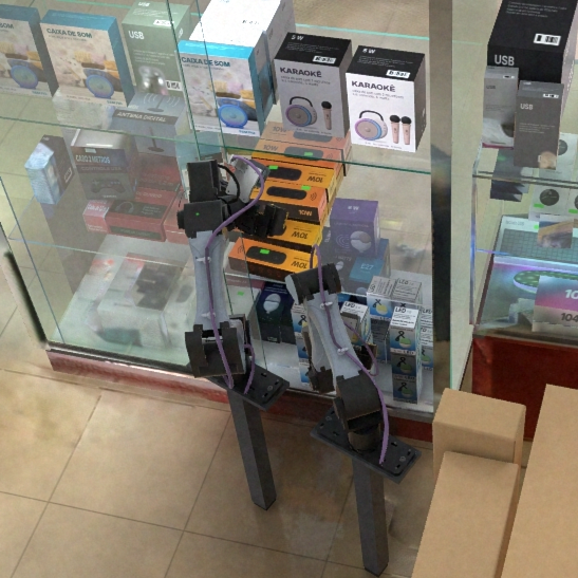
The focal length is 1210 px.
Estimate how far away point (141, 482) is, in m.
2.93
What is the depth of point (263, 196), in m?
2.72
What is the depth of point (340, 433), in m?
2.36
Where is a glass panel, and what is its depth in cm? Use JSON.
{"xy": [208, 119], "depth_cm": 232.5}
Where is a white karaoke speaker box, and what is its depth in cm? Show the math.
Position in the image: (376, 105)
Opposite edges: (385, 48), (387, 148)
Span in pixels = sqrt((387 - 385)**2 + (148 - 48)**2) = 100 px
True span ~ 19.1 cm
Distance from the camera = focal length * true span / span in pixels = 1210 * 19.1 / 100 = 231.1 cm
